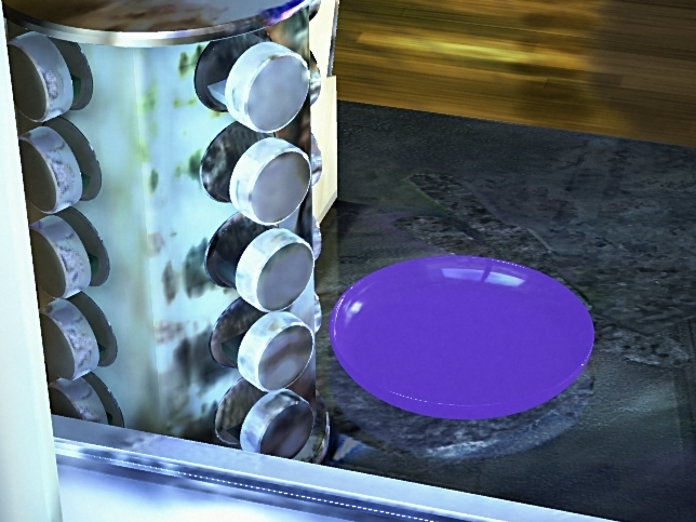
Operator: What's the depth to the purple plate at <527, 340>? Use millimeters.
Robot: ~1205 mm
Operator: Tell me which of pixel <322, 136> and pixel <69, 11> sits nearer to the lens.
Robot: pixel <69, 11>
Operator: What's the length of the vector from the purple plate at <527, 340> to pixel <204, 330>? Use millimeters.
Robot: ~307 mm
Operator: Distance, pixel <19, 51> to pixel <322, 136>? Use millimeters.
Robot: ~442 mm
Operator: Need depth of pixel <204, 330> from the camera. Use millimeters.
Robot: ~982 mm
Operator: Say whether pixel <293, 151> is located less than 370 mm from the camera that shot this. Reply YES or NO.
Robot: NO
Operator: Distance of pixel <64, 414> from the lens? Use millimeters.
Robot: ~1022 mm
